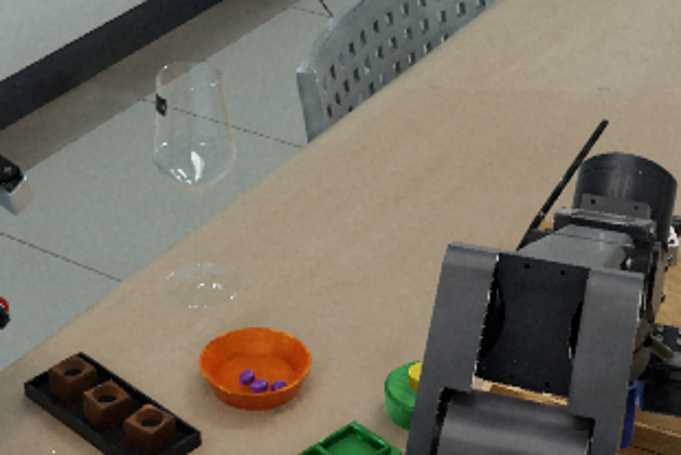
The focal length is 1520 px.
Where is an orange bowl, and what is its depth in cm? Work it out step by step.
Position in the image: (277, 352)
Edge pixels: (199, 369), (309, 369)
Span in pixels = 309 − 199 = 110 px
Real span ≈ 9.3 cm
Depth = focal length × real span ÷ span in pixels = 1520 × 9.3 ÷ 110 = 128.5 cm
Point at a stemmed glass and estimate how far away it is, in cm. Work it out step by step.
Position in the image: (194, 117)
Edge pixels: (191, 61), (199, 309)
Span in pixels = √((199 − 191)² + (309 − 61)²) = 248 px
Real span ≈ 23.4 cm
Depth = focal length × real span ÷ span in pixels = 1520 × 23.4 ÷ 248 = 143.4 cm
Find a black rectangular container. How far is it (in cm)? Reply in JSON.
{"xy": [124, 453], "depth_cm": 121.6}
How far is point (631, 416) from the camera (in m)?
1.08
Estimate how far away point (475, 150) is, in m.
1.64
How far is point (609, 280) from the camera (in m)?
0.65
